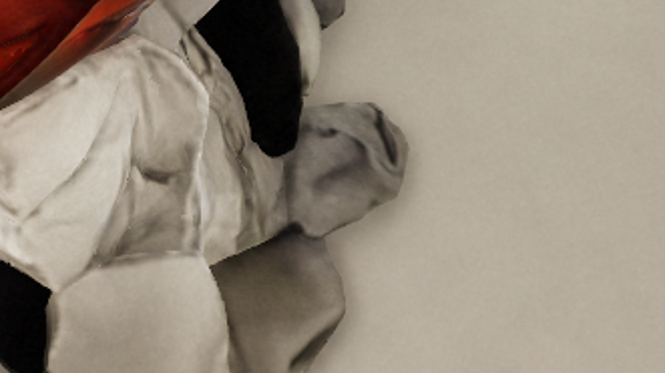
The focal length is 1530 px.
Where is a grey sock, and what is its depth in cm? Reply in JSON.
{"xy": [352, 153], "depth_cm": 82.9}
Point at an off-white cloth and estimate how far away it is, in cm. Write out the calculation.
Pixel: (131, 367)
Opposite edges: (44, 354), (228, 331)
Size in the image = √((228 - 44)² + (354 - 331)²) = 185 px
Real size ≈ 8.7 cm
Depth = focal length · real size / size in the image = 1530 · 8.7 / 185 = 72.0 cm
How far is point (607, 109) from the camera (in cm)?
90.5
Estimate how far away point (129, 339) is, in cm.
70.5
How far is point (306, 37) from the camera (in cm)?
87.8
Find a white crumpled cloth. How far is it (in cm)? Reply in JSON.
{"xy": [65, 145], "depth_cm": 66.0}
